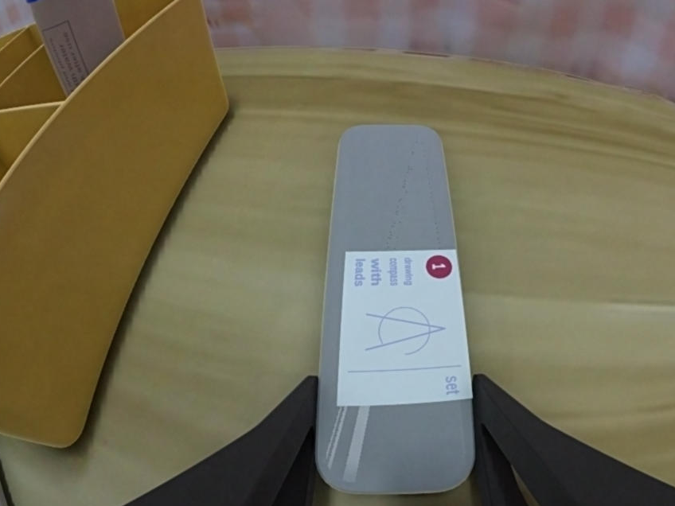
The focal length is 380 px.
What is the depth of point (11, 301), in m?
0.072
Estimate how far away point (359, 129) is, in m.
0.156
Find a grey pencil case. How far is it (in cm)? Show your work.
Position in the image: (376, 301)
Edge pixels: (323, 309), (463, 309)
Size in the image = 463 − 323 = 140 px
True size ≈ 4.2 cm
Distance = focal length × true size ÷ size in the image = 380 × 4.2 ÷ 140 = 11.4 cm
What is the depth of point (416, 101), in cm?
21.3
